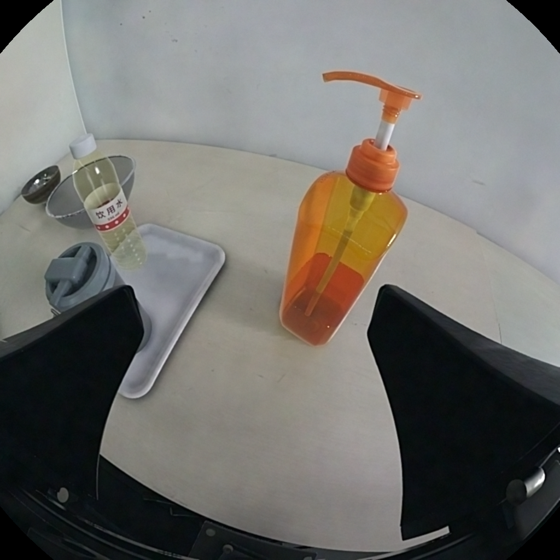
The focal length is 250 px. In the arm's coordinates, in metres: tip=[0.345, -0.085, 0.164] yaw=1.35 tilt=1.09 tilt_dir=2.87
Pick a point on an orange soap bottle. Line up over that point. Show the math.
Orange soap bottle: at (328, 262)
Spot straight below the gripper: (255, 398)
Offset right in the picture: about 0.053 m
Offset up in the picture: about 0.075 m
Picture right, in the arm's axes = (cos(yaw), sin(yaw)) = (cos(1.35), sin(1.35)) = (0.219, 0.976)
Picture up, in the arm's axes = (-sin(yaw), cos(yaw)) = (-0.976, 0.219)
Move = offset right * picture right + offset up * picture up = 0.053 * (0.219, 0.976) + 0.075 * (-0.976, 0.219) = (-0.062, 0.068) m
Goal = tip + move = (0.345, -0.085) + (-0.062, 0.068) = (0.283, -0.017) m
Length of the move = sqrt((-0.062)^2 + 0.068^2) = 0.092 m
Already lined up (within 0.02 m)? 0.092 >= 0.02, so no
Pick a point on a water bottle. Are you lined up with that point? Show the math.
Water bottle: at (104, 194)
Spot straight below the gripper: (255, 398)
Offset right in the picture: about -0.190 m
Offset up in the picture: about 0.175 m
Picture right, in the arm's axes = (cos(yaw), sin(yaw)) = (cos(1.35), sin(1.35)) = (0.219, 0.976)
Picture up, in the arm's axes = (-sin(yaw), cos(yaw)) = (-0.976, 0.219)
Move = offset right * picture right + offset up * picture up = -0.190 * (0.219, 0.976) + 0.175 * (-0.976, 0.219) = (-0.212, -0.147) m
Goal = tip + move = (0.345, -0.085) + (-0.212, -0.147) = (0.133, -0.232) m
Length of the move = sqrt((-0.212)^2 + (-0.147)^2) = 0.258 m
Lined up (within 0.02 m)? 0.258 >= 0.02, so no
